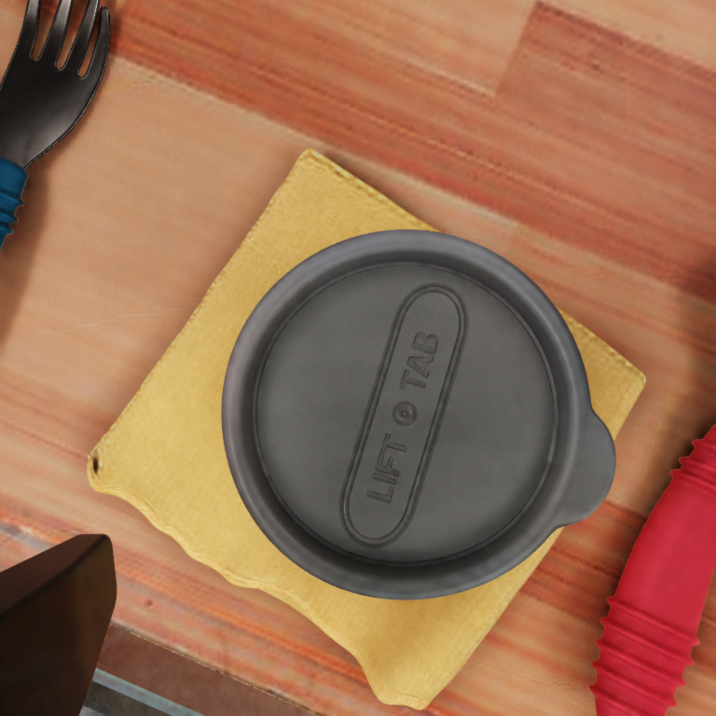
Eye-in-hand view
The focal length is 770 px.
sensor-to-blue handled fork located at column 39, row 110 distance: 21.2 cm
camera-to-spot at column 236, row 651 distance: 20.2 cm
the spot at column 66, row 626 depth value: 9.1 cm
the spot at column 323, row 508 z distance from camera: 14.3 cm
sensor-to-spot at column 85, row 230 distance: 21.2 cm
direct distance the spot at column 85, row 230–the spot at column 66, row 626: 14.4 cm
estimated depth of the spot at column 550, row 158: 21.2 cm
distance from camera to the spot at column 516, row 209: 21.1 cm
